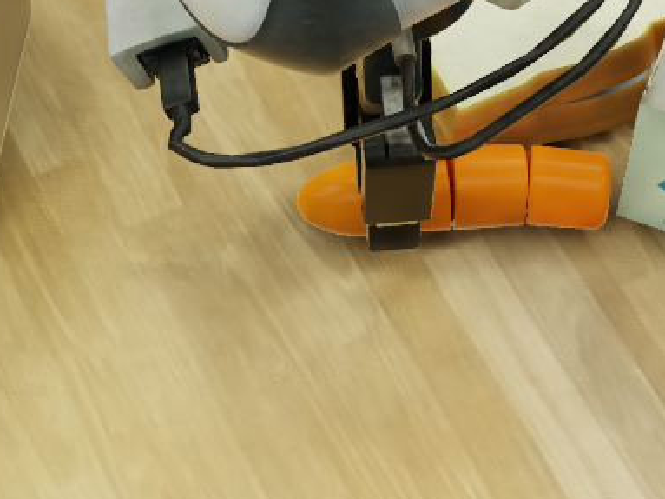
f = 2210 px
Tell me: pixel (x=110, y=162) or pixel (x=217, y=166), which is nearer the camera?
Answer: Pixel (x=217, y=166).
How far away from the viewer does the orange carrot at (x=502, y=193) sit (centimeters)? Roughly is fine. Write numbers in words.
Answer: Ninety-three centimetres.
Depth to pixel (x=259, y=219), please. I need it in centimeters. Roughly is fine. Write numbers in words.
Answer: Ninety-six centimetres.
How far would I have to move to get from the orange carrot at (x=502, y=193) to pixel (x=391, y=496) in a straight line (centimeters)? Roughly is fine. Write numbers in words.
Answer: Fourteen centimetres.
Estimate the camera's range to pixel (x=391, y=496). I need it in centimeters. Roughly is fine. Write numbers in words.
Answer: Eighty-seven centimetres.
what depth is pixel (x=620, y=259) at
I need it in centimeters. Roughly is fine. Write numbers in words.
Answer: Ninety-four centimetres.
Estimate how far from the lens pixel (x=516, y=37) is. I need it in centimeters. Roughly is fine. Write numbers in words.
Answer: Ninety-six centimetres.
